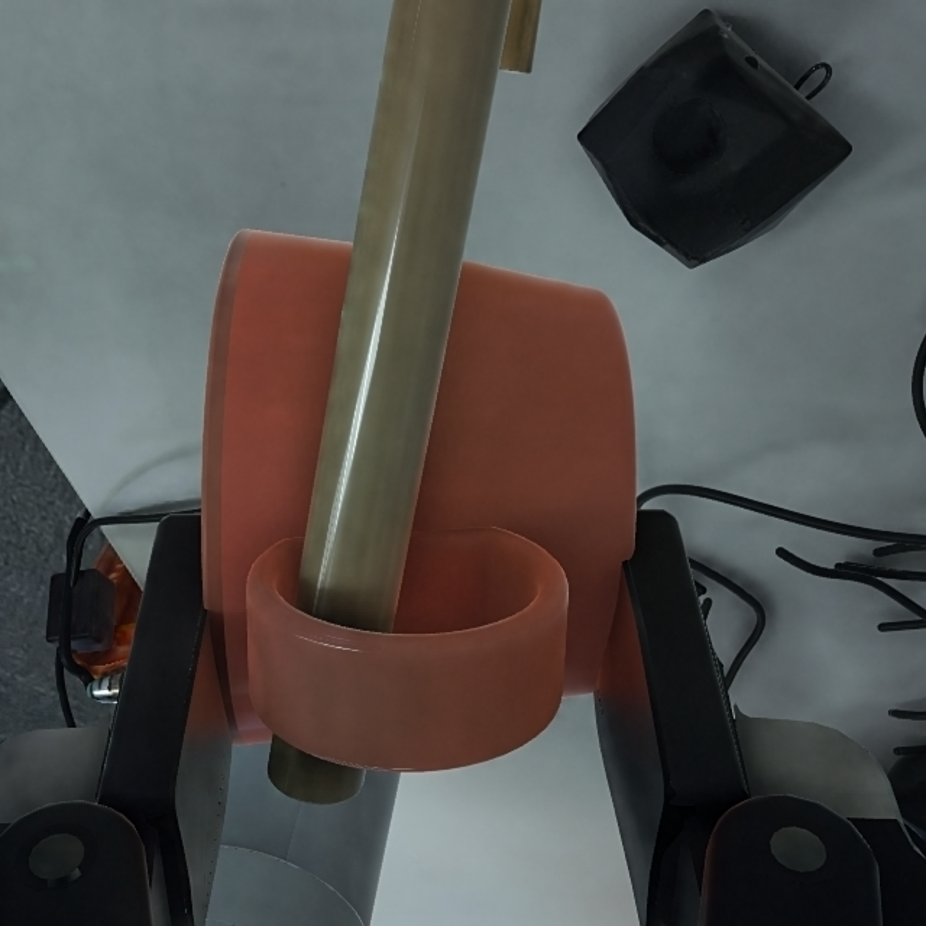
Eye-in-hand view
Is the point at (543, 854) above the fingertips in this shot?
no

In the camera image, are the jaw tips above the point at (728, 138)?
no

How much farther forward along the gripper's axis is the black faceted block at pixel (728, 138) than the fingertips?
approximately 244 millimetres

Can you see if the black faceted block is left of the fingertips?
no

